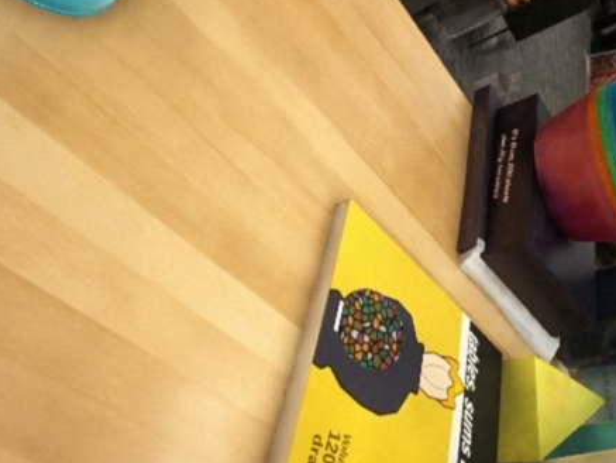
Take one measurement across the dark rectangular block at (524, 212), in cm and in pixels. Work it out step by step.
True span ≈ 18.8 cm
Edge pixels: (494, 123), (565, 334)
Apparent span = √((565 − 494)² + (334 − 123)²) = 223 px
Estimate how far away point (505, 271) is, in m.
0.480
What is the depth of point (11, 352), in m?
0.208
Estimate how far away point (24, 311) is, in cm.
21.4
